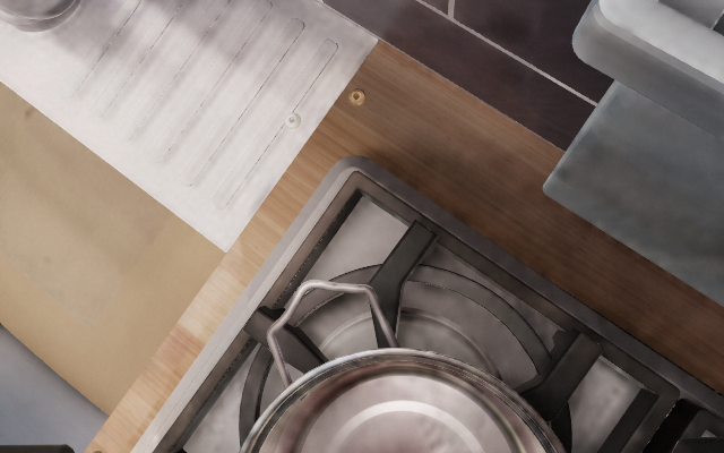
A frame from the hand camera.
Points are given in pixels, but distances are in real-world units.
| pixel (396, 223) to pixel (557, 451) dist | 0.095 m |
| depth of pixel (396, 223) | 0.193 m |
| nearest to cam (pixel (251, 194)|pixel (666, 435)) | pixel (666, 435) |
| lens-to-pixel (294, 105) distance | 0.216 m |
